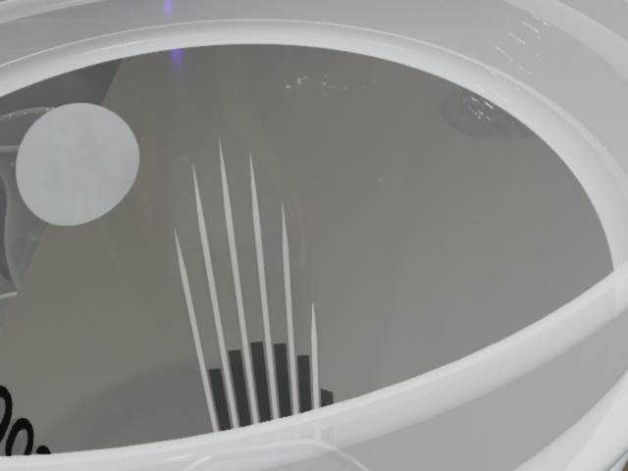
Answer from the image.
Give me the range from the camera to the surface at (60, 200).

approximately 10 cm

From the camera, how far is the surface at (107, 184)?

approximately 11 cm

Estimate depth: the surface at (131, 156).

approximately 11 cm

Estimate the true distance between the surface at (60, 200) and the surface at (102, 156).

approximately 1 cm

